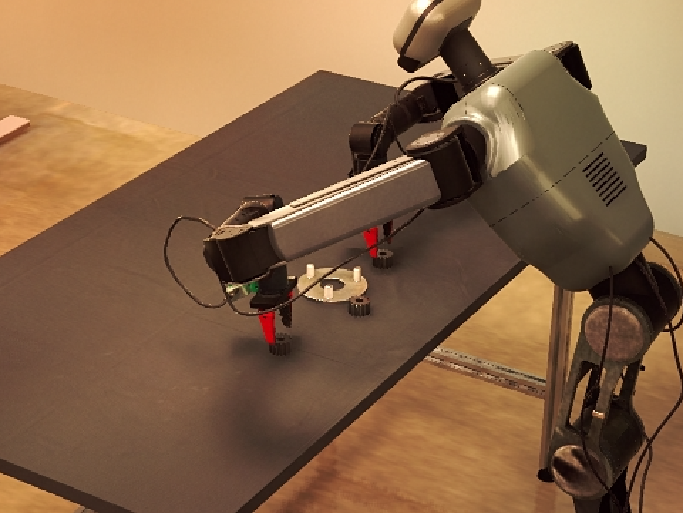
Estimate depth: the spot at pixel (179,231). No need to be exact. Approximately 359 centimetres
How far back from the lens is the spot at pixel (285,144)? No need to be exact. Approximately 400 centimetres
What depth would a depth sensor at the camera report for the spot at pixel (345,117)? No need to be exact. Approximately 415 centimetres
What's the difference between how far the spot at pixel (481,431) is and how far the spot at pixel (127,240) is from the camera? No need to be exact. Approximately 103 centimetres
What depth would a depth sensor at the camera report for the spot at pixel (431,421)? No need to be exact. Approximately 462 centimetres
